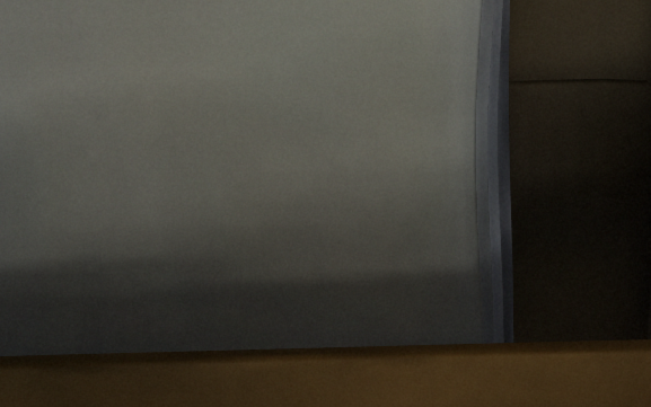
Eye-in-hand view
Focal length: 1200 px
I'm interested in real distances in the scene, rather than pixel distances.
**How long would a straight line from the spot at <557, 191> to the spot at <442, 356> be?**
12.4 cm

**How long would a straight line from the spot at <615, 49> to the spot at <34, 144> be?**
12.9 cm

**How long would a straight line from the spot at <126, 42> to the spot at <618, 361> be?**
8.4 cm

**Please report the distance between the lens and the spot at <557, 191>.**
26.2 cm

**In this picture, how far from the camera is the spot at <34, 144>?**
18.3 cm

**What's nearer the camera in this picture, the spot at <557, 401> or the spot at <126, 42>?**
the spot at <557, 401>

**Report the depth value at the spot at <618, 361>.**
14.5 cm

